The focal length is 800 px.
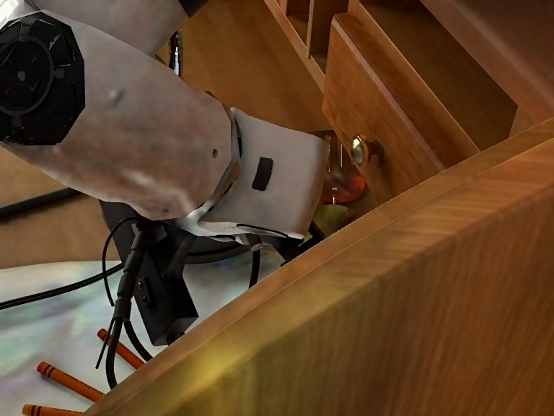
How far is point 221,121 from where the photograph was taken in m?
0.488

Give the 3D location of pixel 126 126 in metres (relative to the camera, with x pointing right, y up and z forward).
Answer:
(-0.078, 0.042, 0.415)

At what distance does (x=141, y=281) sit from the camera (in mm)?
554

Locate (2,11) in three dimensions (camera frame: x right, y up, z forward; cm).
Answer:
(-15.9, 11.4, 46.6)

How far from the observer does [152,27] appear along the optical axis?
1.584ft

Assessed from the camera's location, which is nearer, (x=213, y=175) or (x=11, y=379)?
(x=213, y=175)

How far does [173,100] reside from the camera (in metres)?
0.442

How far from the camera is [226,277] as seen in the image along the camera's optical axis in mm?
698

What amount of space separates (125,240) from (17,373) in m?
0.143

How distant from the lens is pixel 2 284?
0.681 m

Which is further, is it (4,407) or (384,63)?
(4,407)

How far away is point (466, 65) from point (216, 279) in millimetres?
296

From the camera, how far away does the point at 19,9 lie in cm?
45.4

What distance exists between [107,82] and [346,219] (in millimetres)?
318

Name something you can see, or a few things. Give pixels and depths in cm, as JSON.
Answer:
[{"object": "small drawer", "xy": [406, 150], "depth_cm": 49.3}, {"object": "black cord", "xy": [14, 302], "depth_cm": 65.5}]

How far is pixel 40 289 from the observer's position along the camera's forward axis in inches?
26.66

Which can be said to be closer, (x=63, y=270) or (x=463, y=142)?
(x=463, y=142)

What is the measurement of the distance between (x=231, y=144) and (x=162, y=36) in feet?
0.263
